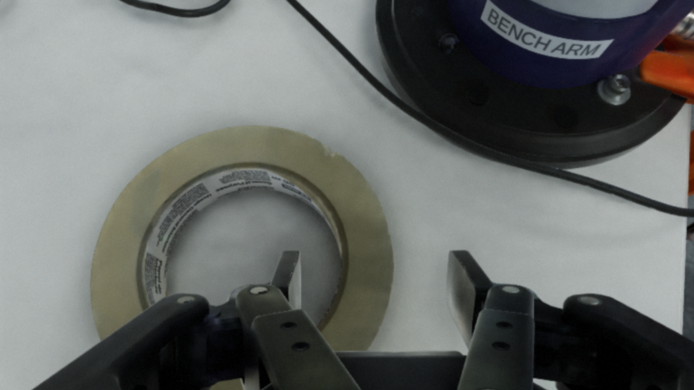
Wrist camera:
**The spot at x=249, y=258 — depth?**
20.8 cm

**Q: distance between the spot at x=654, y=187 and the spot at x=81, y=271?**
26.0 cm

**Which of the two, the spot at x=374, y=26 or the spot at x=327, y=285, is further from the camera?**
the spot at x=374, y=26

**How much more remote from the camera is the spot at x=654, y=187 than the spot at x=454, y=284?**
6.1 cm

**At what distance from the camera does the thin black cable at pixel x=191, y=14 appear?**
22.9 cm

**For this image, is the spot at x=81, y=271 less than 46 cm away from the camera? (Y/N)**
Y

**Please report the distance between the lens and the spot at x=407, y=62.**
22.8 cm

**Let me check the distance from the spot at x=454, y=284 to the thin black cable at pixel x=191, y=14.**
17.6 cm

